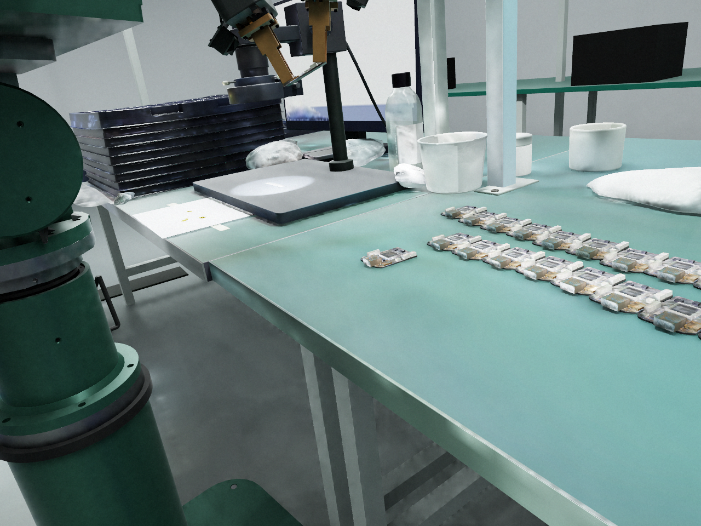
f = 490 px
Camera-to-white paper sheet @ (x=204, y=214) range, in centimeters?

80.6 centimetres

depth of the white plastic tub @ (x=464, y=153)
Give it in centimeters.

73.2 centimetres

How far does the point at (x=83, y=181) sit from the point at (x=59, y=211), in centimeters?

105.8 centimetres

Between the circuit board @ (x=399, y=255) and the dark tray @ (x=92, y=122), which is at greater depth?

the dark tray

